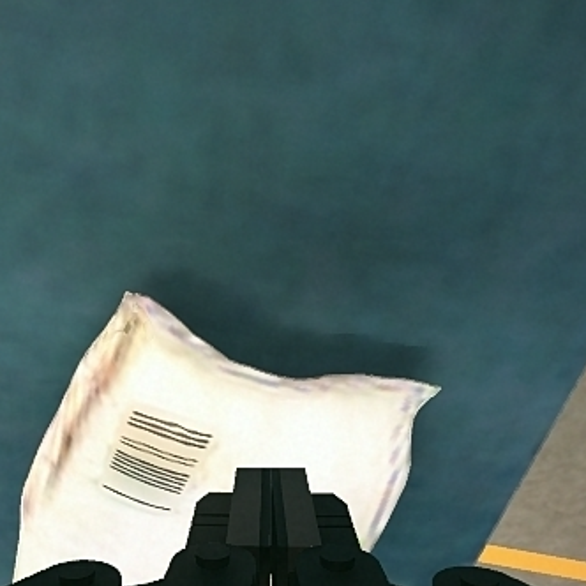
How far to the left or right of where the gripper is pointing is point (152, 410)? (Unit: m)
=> I'd say 0.031m left.
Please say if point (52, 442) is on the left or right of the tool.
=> Looks like left.
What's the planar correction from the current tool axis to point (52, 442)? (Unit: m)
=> The gripper should go 0.064m left and 0.010m down.
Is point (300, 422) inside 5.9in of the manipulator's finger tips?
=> Yes.
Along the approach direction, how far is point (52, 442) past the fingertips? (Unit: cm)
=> It's 8.0cm.
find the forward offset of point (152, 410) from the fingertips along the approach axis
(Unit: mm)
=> 61mm more.
